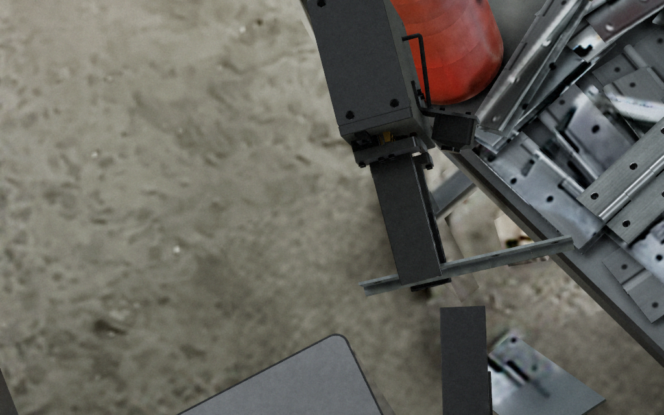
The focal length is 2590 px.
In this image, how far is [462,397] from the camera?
1420mm

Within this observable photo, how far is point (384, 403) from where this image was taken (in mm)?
2128

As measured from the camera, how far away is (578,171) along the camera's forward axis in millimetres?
1931

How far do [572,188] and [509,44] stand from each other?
0.149 meters

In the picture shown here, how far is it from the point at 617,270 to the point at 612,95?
14.0 cm

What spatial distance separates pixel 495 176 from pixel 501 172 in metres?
0.015

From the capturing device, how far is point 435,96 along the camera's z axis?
197.3cm

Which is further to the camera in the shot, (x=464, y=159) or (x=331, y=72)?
(x=464, y=159)

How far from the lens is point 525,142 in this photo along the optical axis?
6.376ft

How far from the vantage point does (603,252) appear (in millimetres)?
1900

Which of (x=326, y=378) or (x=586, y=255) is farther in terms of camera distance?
(x=326, y=378)

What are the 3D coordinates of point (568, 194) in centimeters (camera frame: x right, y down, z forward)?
(17.4, -0.9, 191.1)

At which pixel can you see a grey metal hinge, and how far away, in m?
(518,256), 1.554 m

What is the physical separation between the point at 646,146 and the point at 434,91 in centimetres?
17.0

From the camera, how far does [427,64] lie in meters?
1.929

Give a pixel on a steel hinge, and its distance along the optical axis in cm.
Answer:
(509, 89), 194.4 cm

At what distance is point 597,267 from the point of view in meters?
1.896

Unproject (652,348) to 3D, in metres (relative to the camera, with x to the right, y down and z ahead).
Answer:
(0.227, 0.100, 1.841)

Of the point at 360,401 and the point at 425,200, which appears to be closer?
the point at 425,200
